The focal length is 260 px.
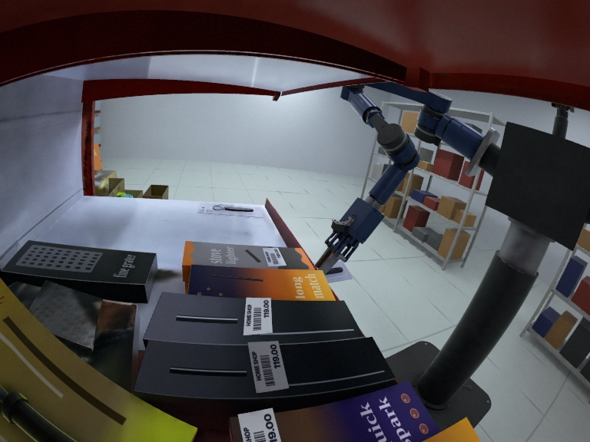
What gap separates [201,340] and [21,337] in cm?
16.2

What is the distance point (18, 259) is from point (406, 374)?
1198 millimetres

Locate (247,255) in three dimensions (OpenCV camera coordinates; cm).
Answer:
(-6.7, 4.8, 36.7)

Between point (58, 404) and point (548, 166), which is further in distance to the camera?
point (548, 166)

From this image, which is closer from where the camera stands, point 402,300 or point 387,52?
point 387,52

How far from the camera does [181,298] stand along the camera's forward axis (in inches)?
9.34

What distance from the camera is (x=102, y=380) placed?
5.17 inches

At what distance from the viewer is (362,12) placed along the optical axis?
0.349ft

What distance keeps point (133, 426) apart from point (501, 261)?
808 mm

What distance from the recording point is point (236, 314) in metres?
0.23

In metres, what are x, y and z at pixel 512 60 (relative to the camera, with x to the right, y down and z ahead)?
(0.119, -0.088, 0.090)

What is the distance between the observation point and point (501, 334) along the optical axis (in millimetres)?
572

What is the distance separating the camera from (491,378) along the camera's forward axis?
1.21 metres

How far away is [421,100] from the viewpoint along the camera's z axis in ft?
2.31

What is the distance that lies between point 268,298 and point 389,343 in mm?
1596

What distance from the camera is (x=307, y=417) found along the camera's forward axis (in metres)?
0.15

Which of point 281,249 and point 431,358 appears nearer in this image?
point 281,249
